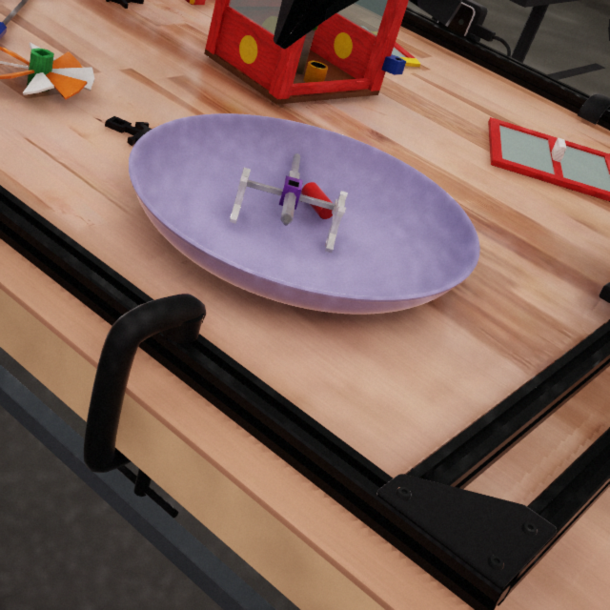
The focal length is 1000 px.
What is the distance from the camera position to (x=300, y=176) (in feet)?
2.611

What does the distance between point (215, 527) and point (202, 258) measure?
171 millimetres

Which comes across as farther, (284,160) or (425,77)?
(425,77)

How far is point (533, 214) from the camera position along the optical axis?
0.873m

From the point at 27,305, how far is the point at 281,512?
0.199m

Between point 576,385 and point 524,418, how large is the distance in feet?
0.241

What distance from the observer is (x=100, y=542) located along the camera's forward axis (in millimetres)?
1414

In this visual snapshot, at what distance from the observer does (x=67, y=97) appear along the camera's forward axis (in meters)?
0.794

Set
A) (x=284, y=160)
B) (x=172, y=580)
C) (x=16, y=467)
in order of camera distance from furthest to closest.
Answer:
1. (x=16, y=467)
2. (x=172, y=580)
3. (x=284, y=160)

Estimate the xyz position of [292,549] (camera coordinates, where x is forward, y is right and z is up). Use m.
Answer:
(0.491, -0.006, -0.120)

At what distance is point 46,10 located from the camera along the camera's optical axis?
97.5 cm

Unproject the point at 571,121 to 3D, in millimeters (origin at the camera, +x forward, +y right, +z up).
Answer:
(1117, 297, 205)

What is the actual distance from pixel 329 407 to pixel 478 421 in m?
0.085

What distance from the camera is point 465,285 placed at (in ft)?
2.407

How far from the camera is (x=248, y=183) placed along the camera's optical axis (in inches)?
28.35

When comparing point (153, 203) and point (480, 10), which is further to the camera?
point (480, 10)

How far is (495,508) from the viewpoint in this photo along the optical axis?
499mm
